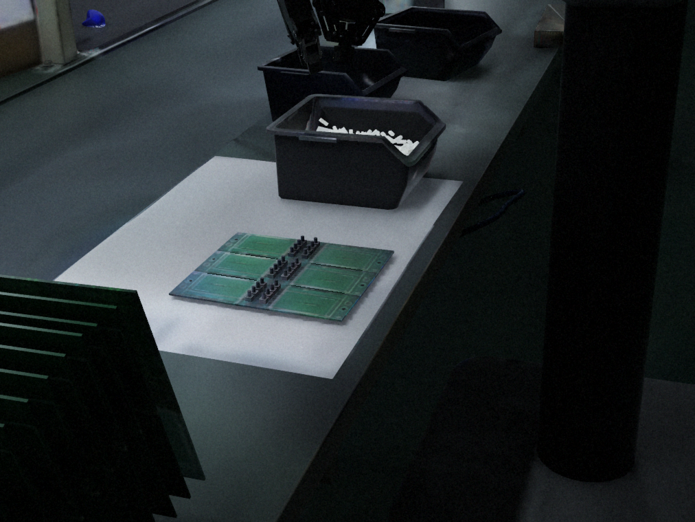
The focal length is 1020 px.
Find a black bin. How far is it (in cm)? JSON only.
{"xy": [435, 42], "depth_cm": 140.3}
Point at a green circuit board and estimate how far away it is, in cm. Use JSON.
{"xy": [334, 276], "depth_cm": 87.9}
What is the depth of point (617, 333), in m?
1.259
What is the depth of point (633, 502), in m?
1.316
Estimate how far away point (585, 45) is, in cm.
113.1
